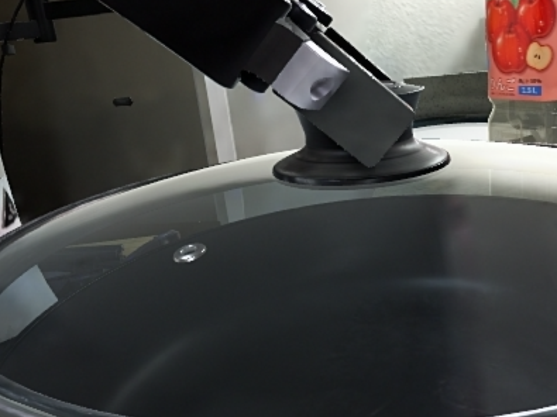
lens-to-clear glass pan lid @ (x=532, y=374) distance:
0.102 m
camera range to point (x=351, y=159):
0.190 m
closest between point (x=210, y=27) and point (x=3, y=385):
point (x=3, y=385)
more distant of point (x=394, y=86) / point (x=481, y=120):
point (x=481, y=120)
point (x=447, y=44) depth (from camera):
1.169 m
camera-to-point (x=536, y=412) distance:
0.093 m
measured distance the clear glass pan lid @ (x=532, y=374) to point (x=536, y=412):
0.010 m
